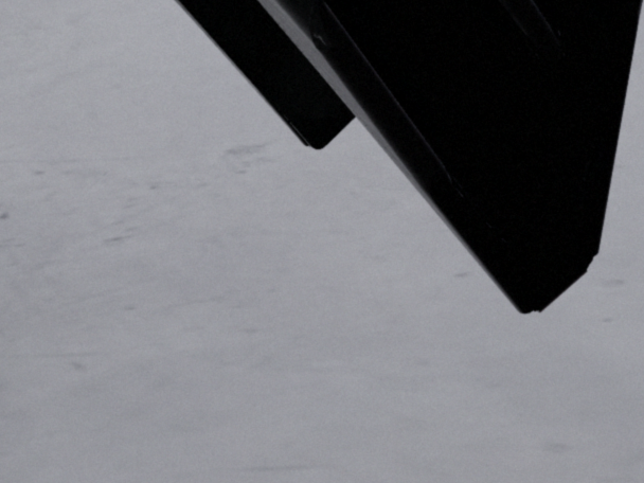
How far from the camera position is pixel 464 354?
0.869m

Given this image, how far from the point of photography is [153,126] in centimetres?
102.5

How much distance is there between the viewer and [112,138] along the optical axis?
3.347ft

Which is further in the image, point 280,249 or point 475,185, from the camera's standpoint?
point 280,249

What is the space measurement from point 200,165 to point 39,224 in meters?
0.050

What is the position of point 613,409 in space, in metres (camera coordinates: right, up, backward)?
(0.065, -0.038, -0.834)

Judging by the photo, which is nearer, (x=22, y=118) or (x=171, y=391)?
(x=171, y=391)

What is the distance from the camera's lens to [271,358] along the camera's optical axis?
2.883 ft

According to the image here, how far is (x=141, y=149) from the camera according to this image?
1.010 metres

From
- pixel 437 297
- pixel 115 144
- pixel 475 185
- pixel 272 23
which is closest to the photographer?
pixel 475 185

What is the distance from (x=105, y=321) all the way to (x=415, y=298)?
0.250ft

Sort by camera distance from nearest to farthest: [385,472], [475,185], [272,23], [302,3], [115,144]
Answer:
[302,3], [475,185], [272,23], [385,472], [115,144]

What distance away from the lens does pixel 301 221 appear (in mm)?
952

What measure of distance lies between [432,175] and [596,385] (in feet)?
1.273

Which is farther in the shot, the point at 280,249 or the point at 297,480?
the point at 280,249

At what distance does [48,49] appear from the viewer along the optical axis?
1.091 m

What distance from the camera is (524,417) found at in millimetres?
835

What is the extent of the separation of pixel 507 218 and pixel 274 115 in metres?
0.550

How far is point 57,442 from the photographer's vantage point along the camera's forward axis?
85.0 cm

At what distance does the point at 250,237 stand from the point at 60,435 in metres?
0.112

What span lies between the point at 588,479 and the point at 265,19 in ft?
0.961

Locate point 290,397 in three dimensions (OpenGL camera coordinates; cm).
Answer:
(-0.7, -3.6, -85.8)

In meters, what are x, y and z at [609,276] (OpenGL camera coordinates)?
(0.070, -0.009, -0.900)
